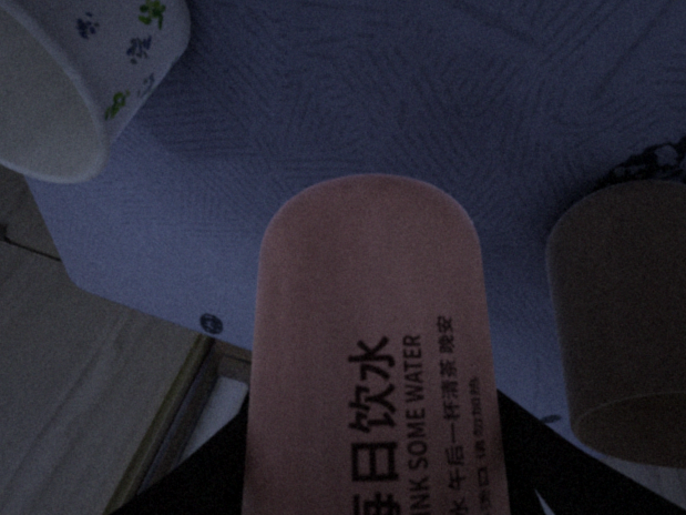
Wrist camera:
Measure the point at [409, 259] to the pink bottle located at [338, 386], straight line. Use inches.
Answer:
approximately 1 inch
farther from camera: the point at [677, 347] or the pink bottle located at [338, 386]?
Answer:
the point at [677, 347]
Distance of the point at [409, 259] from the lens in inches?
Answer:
approximately 3 inches
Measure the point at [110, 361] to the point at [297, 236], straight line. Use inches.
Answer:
approximately 24 inches
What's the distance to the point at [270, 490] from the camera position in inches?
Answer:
approximately 3 inches
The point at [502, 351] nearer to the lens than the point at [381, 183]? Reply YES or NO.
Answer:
NO
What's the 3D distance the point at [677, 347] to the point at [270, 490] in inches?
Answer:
approximately 5 inches
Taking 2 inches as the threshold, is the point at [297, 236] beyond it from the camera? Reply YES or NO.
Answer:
YES
